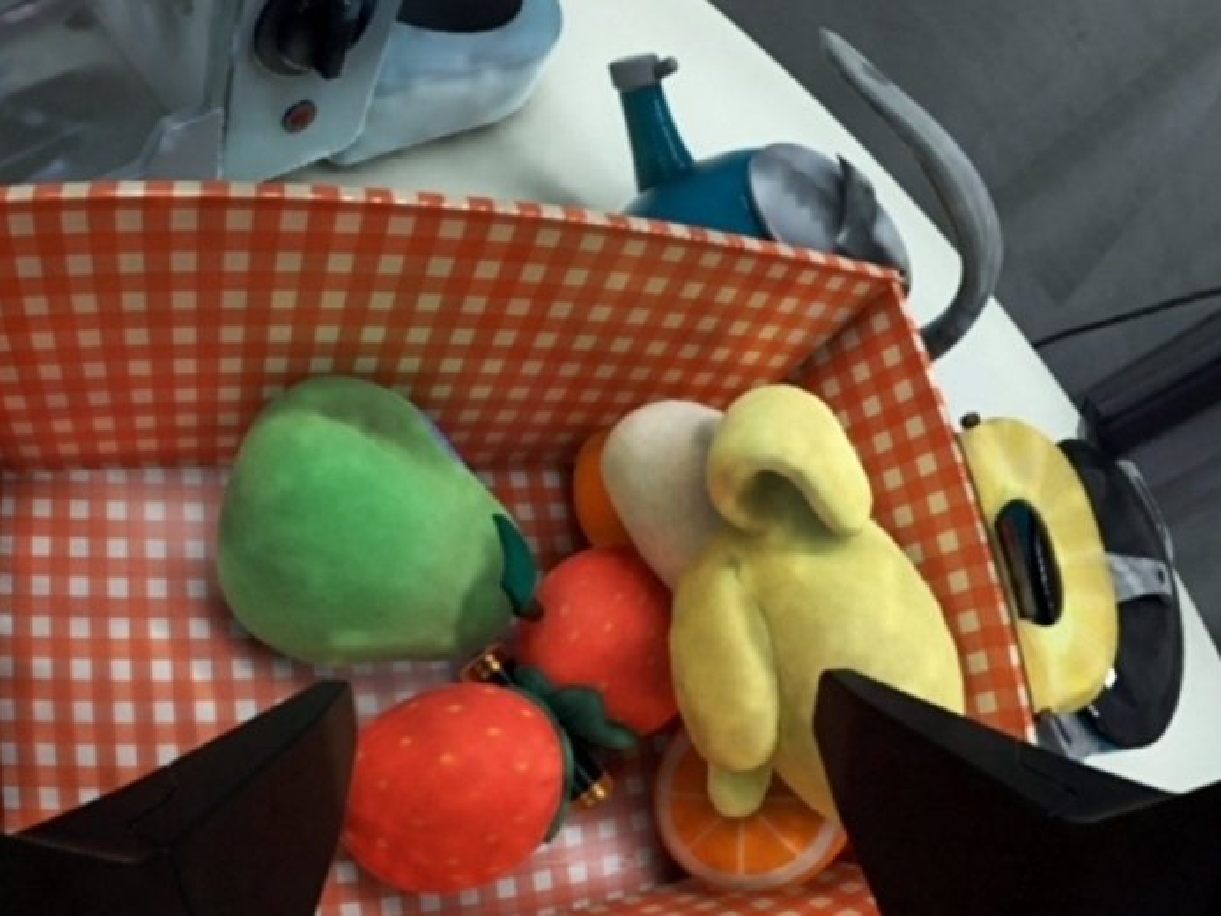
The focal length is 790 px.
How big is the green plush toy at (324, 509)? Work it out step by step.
True size ≈ 6.9 cm
Edge pixels: (253, 424), (450, 659)
Apparent size = √((450 − 253)² + (659 − 424)²) = 307 px
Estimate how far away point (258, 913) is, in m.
0.072
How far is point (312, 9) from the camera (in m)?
0.154
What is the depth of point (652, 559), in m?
0.188
